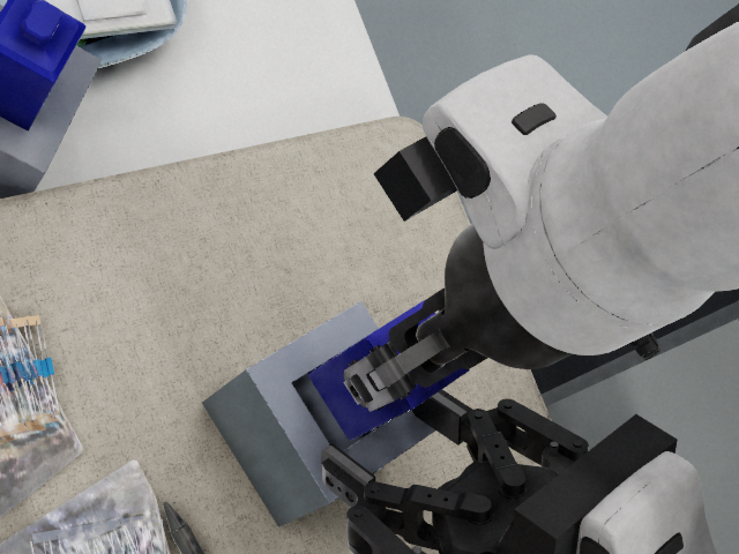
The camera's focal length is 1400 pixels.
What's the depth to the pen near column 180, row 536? 0.80 metres
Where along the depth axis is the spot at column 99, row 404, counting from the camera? 0.82 metres
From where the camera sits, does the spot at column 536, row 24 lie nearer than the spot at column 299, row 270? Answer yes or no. no
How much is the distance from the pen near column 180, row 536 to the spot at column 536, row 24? 1.44 metres
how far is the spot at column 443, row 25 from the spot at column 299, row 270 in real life 1.18 metres
